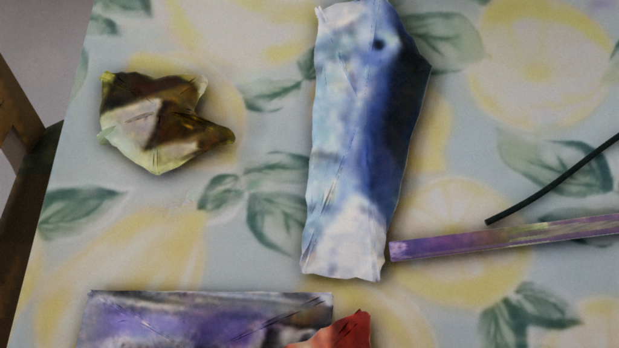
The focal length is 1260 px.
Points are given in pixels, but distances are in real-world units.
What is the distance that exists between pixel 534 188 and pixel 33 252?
0.248 metres

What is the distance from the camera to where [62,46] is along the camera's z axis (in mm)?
1633

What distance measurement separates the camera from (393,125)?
0.623 m

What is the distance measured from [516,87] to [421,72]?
4.9 centimetres

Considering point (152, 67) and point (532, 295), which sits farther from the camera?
point (152, 67)

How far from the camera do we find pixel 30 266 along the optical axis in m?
0.619

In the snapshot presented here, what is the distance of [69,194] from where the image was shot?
0.635 meters

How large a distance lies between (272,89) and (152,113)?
0.064 metres

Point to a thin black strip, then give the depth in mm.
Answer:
(540, 192), 605 mm

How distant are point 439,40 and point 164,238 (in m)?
0.177

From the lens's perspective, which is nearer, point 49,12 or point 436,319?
point 436,319

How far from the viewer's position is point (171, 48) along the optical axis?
0.673 m

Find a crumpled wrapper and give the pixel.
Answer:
(167,112)

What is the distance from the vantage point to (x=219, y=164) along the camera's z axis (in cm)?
63.5

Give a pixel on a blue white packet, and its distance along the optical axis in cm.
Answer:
[358,121], 62.1 cm

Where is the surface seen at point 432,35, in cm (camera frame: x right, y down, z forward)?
(6.4, -7.2, 65.9)

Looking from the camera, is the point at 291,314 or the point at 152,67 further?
the point at 152,67

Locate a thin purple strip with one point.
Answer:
(448, 248)

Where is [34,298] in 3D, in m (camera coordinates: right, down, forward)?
(-0.133, 0.060, 0.609)

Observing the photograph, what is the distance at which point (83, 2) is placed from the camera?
166.4cm

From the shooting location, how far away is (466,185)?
615 mm
